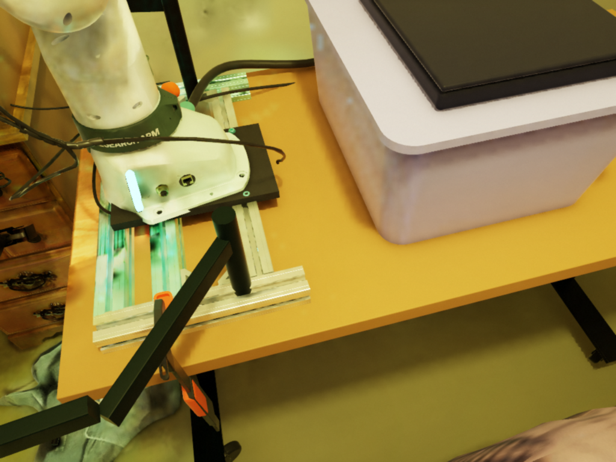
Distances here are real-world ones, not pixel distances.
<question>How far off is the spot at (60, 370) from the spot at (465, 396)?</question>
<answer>Approximately 1.074 m</answer>
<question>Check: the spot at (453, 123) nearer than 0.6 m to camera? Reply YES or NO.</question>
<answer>YES</answer>
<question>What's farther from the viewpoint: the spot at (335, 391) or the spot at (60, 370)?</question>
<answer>The spot at (335, 391)</answer>
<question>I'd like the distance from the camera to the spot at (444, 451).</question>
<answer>Approximately 1.176 m</answer>
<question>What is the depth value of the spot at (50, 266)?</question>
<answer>Approximately 1.120 m</answer>
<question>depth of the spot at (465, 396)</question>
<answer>Approximately 1.260 m</answer>
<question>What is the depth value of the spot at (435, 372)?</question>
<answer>Approximately 1.304 m</answer>
